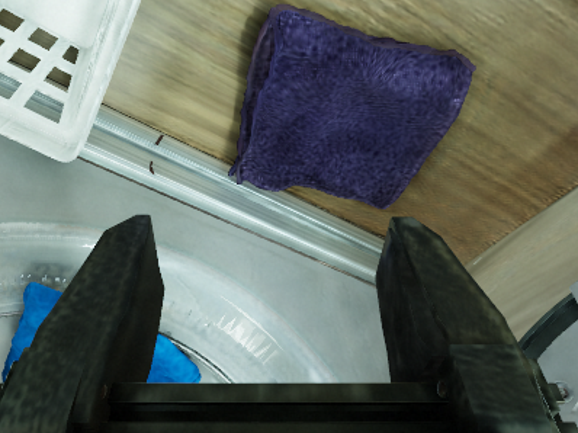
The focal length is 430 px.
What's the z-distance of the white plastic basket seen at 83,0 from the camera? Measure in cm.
Maybe 20.1 centimetres.

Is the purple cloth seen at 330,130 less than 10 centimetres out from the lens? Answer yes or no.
No.

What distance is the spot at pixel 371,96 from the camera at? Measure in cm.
The depth is 22.9 centimetres.

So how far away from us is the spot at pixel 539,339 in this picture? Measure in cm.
About 19.8 centimetres from the camera.

